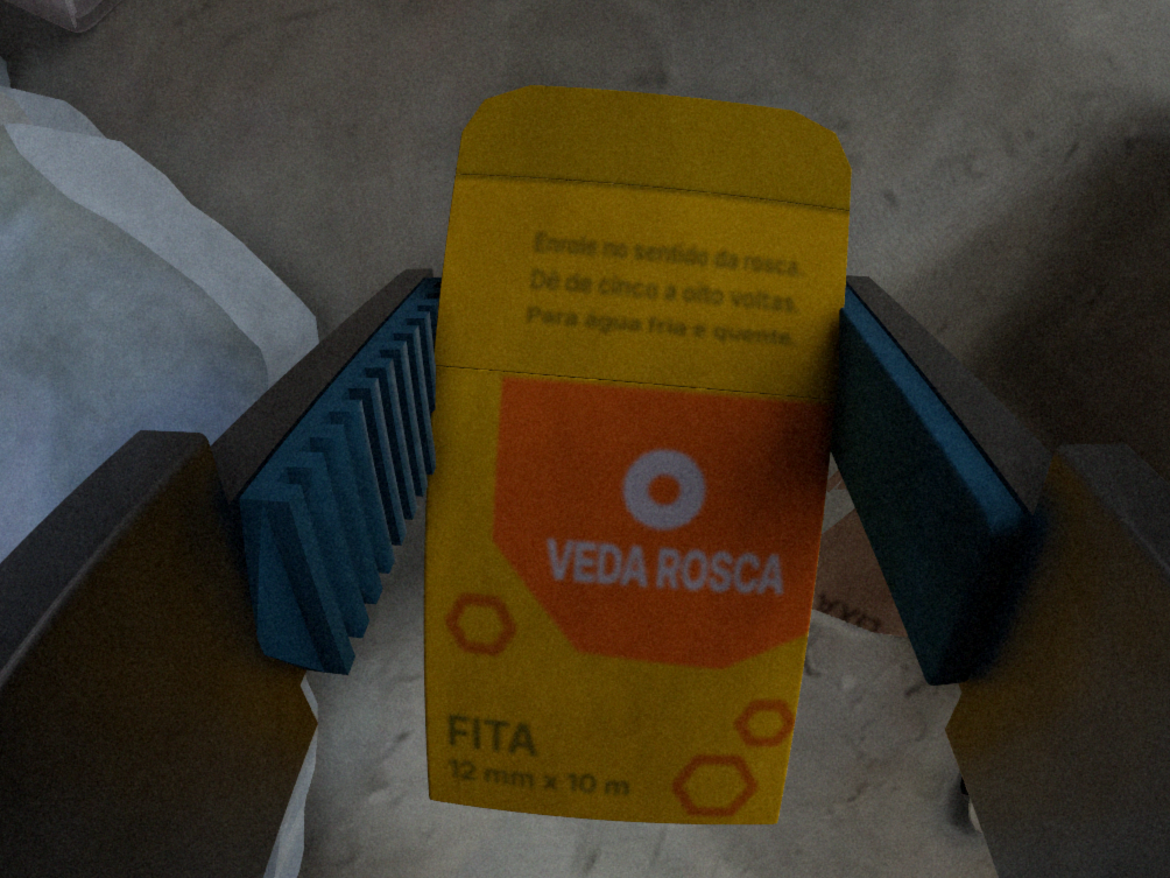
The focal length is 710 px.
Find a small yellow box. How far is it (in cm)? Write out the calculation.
Pixel: (642, 320)
Opposite edges: (433, 440), (828, 473)
Apparent span = √((828 - 433)² + (473 - 440)²) = 396 px
Actual span ≈ 4.3 cm
Distance = focal length · actual span / apparent span = 710 · 4.3 / 396 = 7.7 cm
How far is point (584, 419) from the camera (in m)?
0.07
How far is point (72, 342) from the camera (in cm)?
7.2
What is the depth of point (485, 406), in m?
0.07
